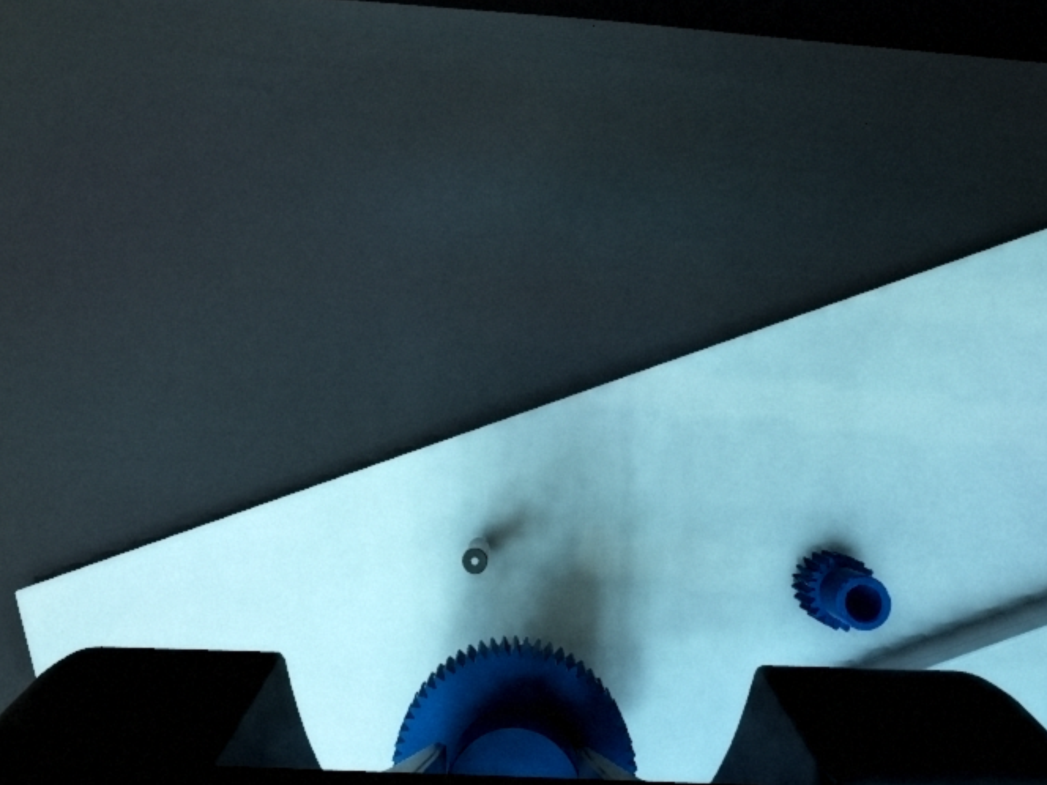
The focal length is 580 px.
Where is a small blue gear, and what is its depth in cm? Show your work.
Pixel: (852, 602)
Edge pixels: (825, 625), (857, 560)
Apparent size = √((857 - 825)² + (625 - 560)²) = 72 px
True size ≈ 2.3 cm
Distance = focal length × true size / apparent size = 580 × 2.3 / 72 = 18.5 cm
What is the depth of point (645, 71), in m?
0.21
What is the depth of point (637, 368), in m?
0.20
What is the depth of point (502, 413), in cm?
20.3
